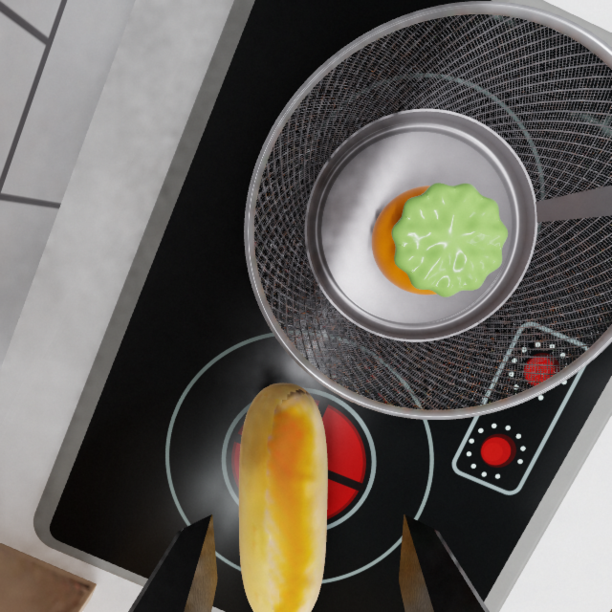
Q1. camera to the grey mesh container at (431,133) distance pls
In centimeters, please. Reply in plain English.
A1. From the lens, the grey mesh container at (431,133) is about 18.0 centimeters away.

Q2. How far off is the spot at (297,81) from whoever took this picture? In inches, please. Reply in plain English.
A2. Along the camera's viewing axis, the spot at (297,81) is 7.1 inches out.

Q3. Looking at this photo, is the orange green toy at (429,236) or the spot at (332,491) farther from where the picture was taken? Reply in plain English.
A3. Of the orange green toy at (429,236) and the spot at (332,491), the more remote from the camera is the spot at (332,491).

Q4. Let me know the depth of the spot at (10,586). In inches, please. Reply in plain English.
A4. The range from the camera to the spot at (10,586) is 7.7 inches.

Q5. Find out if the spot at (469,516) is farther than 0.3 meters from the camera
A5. nope

